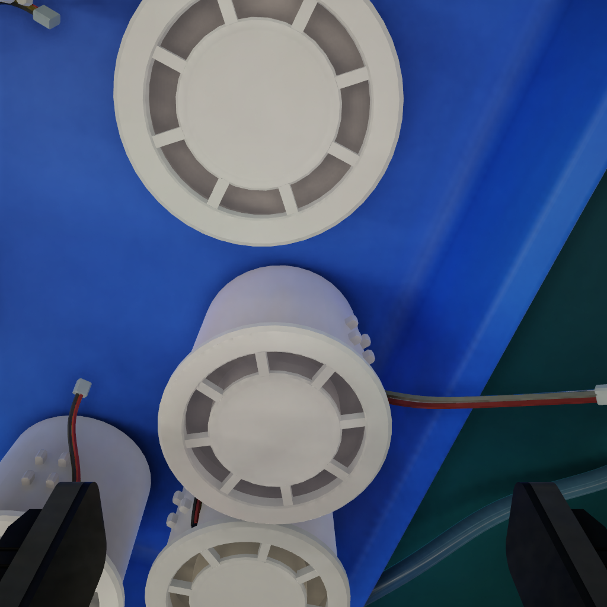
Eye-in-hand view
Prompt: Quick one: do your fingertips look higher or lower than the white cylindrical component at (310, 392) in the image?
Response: Lower

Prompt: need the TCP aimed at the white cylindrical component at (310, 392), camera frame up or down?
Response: Up

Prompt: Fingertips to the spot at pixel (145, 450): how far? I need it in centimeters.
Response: 10.1 cm

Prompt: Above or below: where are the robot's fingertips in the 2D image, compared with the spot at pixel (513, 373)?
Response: Below

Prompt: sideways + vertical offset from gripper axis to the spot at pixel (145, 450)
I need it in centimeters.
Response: 5.6 cm to the left, 3.9 cm down

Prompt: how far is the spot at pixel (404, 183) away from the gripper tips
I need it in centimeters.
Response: 9.7 cm

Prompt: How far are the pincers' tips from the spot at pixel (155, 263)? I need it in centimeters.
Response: 9.1 cm

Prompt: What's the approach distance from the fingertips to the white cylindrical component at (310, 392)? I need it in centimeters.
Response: 1.8 cm

